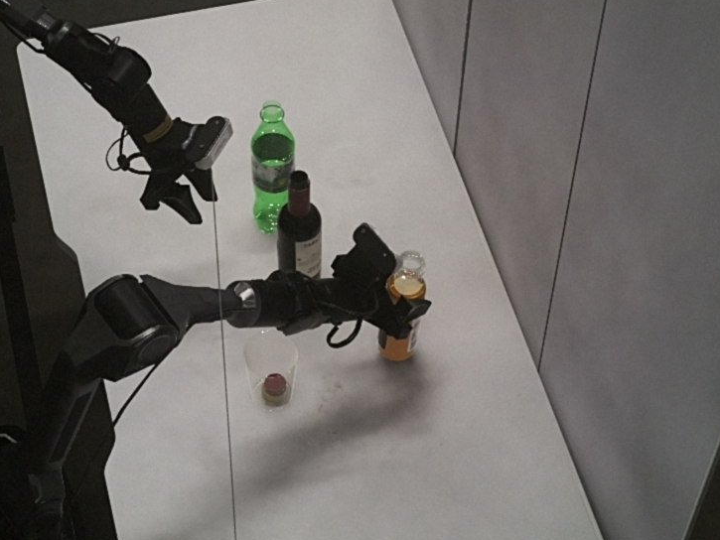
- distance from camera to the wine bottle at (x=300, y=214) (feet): 8
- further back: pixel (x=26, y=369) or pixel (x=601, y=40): pixel (x=26, y=369)
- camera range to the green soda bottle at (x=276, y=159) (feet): 8
